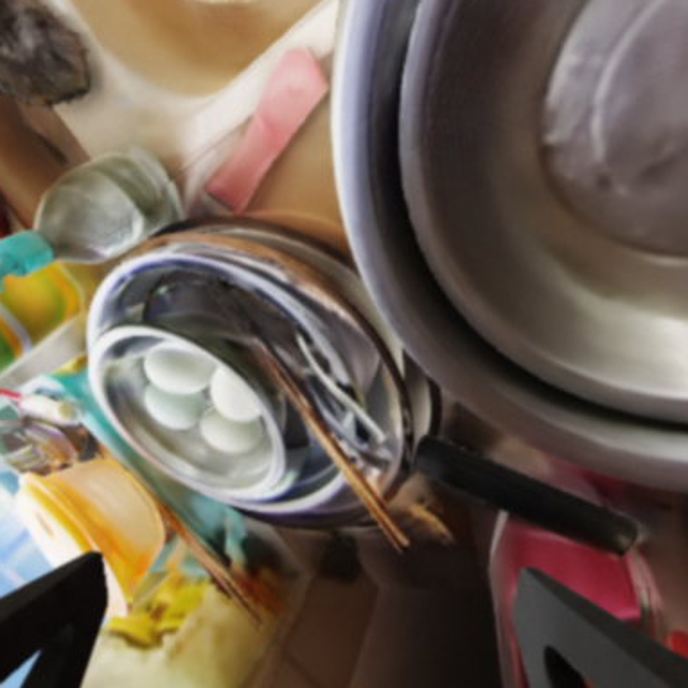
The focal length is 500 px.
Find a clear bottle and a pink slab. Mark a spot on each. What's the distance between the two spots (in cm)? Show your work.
Clear bottle: pixel (85, 211), depth ≈ 37.0 cm
Pink slab: pixel (286, 103), depth ≈ 33.7 cm
Gap across the image ≈ 16.3 cm
Depth gap = 37.0 - 33.7 = 3.3 cm
Total distance = sqrt(gap across the image^2 + depth gap^2) = sqrt(16.3^2 + 3.3^2) = 16.6 cm
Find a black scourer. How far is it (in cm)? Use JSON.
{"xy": [6, 42], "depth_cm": 35.7}
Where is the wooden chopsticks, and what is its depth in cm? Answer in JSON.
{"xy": [295, 392], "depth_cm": 35.1}
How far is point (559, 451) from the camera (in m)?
0.292
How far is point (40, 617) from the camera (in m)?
0.084
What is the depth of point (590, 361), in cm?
28.8
